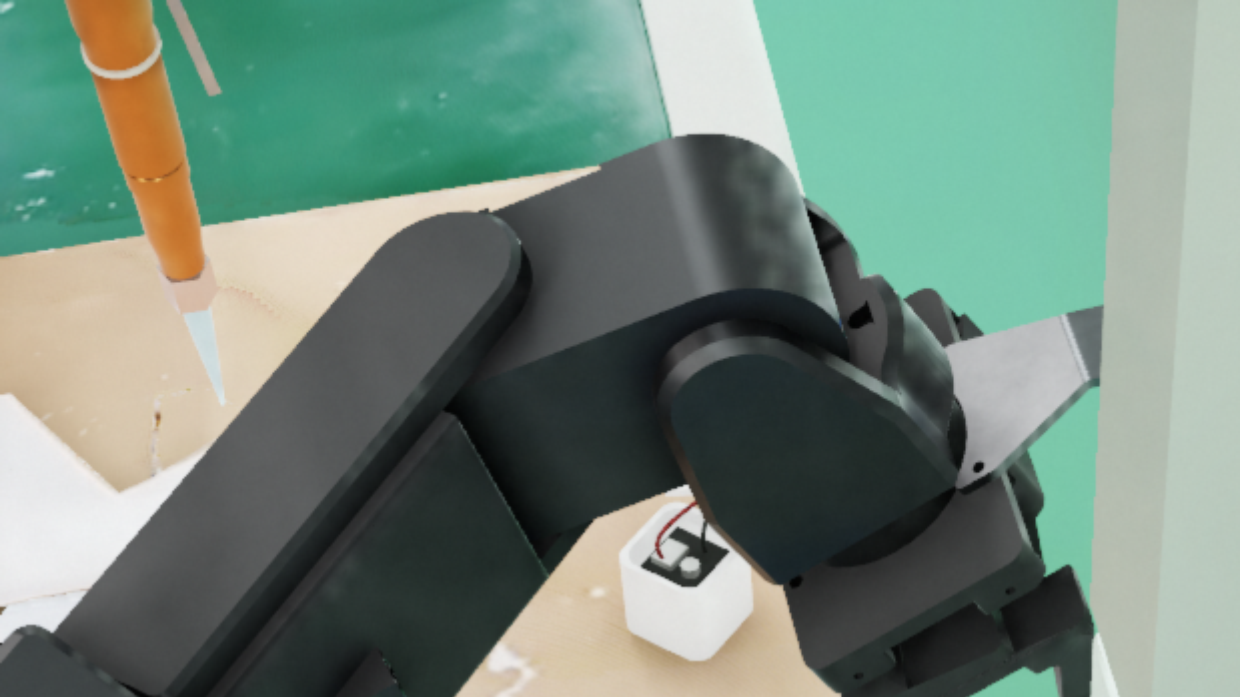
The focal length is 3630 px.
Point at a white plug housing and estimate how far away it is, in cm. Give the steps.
Position in the image: (686, 585)
Opposite edges: (632, 538), (732, 631)
Span in the image = sqrt((732 - 632)^2 + (631 - 538)^2) = 137 px
Real span ≈ 4.3 cm
Distance = focal length * real span / span in the image = 3630 * 4.3 / 137 = 113.9 cm
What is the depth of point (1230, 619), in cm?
55.3
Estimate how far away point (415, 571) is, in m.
0.844
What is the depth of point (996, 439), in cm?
91.9
